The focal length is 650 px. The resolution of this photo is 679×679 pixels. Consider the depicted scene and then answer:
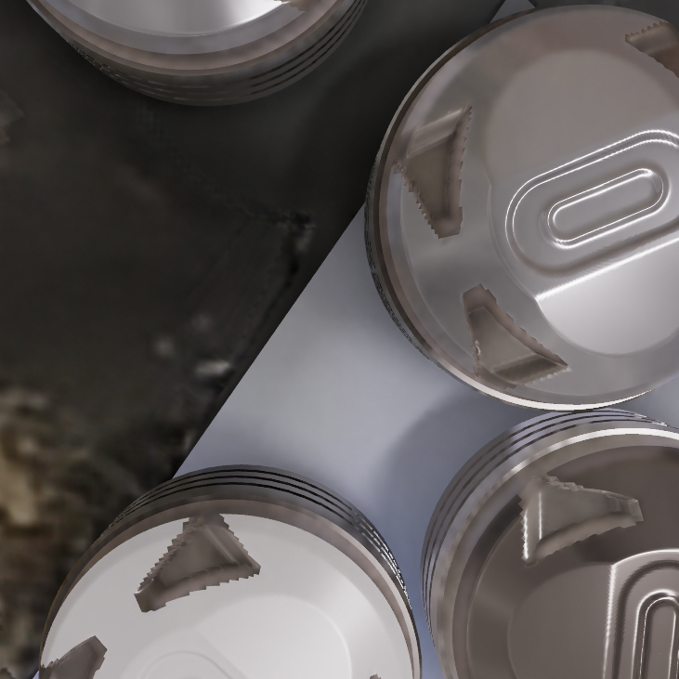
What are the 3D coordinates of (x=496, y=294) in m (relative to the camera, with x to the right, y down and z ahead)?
(0.029, -0.008, 0.120)

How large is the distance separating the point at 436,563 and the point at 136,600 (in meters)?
0.063

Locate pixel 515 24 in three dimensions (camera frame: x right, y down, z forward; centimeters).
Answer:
(3.3, -5.9, 12.2)

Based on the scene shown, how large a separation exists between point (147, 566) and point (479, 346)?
0.256ft

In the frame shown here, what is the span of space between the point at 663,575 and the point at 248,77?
129 millimetres

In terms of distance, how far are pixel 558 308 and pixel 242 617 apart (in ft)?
0.273

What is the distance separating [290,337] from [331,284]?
1.7 centimetres

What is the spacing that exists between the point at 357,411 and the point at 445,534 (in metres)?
0.038

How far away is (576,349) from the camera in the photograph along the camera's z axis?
0.122m

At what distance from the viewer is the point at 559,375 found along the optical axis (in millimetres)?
125

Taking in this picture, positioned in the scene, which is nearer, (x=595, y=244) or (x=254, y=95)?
(x=595, y=244)

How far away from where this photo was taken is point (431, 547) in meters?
0.151

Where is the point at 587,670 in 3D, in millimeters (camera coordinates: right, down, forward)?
(48, 64, 126)

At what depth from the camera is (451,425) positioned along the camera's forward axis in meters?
0.167

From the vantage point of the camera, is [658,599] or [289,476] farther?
[289,476]

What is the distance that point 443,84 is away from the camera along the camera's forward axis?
122mm

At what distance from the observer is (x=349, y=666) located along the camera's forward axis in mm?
127

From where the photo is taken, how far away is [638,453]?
130 mm

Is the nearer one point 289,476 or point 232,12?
point 232,12

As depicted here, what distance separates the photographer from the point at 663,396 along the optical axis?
0.167 metres

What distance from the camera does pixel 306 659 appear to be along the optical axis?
0.126 meters
